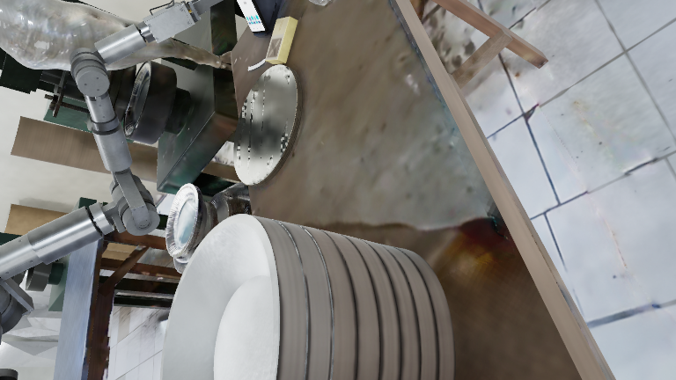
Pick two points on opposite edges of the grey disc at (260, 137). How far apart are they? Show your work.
True size ~ 24.7 cm
Edges: (245, 183), (284, 66)
Size in pixels = sqrt((284 - 245)**2 + (183 - 66)**2) = 123 px
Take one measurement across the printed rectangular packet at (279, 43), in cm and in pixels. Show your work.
True size ~ 9.7 cm
Edges: (274, 64), (288, 16)
Size in pixels = sqrt((288 - 274)**2 + (64 - 16)**2) = 50 px
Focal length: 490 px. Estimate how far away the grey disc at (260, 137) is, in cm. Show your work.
Distance from the camera = focal length * true size / size in pixels = 490 * 24.7 / 123 = 98.4 cm
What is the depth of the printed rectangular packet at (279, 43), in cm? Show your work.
Distance from the camera = focal length * true size / size in pixels = 490 * 9.7 / 50 = 95.1 cm
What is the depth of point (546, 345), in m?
0.447
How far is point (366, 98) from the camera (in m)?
0.746
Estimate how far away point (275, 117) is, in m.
0.942
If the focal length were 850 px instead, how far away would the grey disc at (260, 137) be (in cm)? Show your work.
Distance from the camera = focal length * true size / size in pixels = 850 * 24.7 / 123 = 170.7 cm
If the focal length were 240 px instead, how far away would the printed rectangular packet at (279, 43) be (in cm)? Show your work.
Distance from the camera = focal length * true size / size in pixels = 240 * 9.7 / 50 = 46.6 cm
